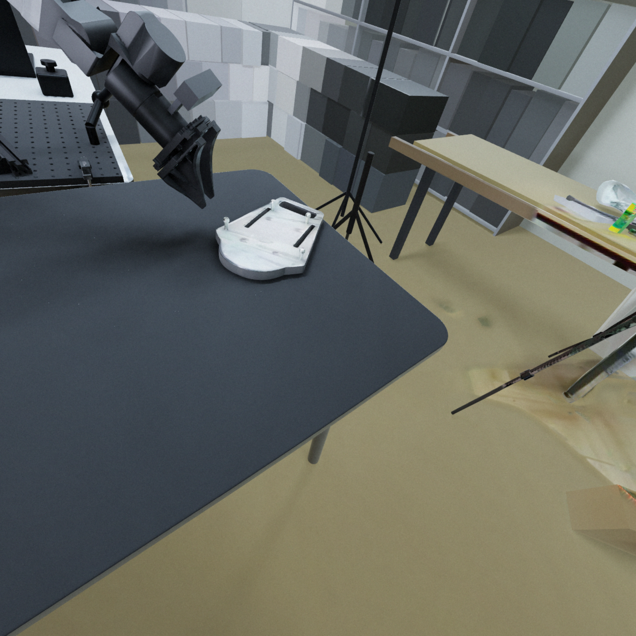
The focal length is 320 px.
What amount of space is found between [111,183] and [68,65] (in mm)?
957

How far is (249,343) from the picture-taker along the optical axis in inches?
19.01

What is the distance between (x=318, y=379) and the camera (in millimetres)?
462

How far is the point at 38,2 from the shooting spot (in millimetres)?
402

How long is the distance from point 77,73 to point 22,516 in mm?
1542

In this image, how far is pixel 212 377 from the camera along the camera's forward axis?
0.434 m

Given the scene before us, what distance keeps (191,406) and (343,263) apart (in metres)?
0.403

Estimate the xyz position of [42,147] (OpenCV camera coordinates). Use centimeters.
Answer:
(-64.9, -40.1, 76.2)

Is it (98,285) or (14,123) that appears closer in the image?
(98,285)

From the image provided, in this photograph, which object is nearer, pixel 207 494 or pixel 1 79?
pixel 207 494

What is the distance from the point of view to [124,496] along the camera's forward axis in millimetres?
326

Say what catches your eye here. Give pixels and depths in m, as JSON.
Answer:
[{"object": "black box", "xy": [54, 79], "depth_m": 0.987}, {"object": "base plate", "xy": [241, 248], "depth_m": 0.602}]

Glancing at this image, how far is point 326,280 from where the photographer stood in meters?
0.617

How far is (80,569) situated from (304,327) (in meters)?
0.368

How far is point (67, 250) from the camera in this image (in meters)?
0.544

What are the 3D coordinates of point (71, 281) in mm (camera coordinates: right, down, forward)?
(-380, -56, 500)

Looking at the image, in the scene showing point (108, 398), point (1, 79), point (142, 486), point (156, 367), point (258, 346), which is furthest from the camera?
point (1, 79)

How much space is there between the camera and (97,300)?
0.485 m
